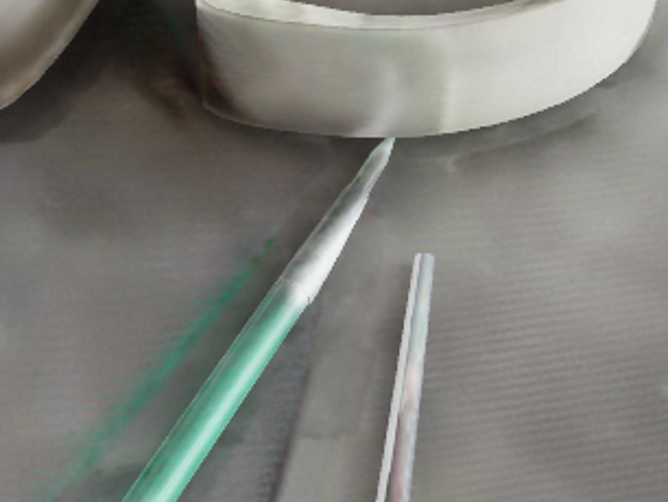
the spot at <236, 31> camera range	28.6 cm
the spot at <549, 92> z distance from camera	30.2 cm
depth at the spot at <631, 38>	30.5 cm
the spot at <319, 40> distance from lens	28.5 cm
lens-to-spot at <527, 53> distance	29.2 cm
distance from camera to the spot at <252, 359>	28.0 cm
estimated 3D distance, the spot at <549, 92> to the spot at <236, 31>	4.3 cm
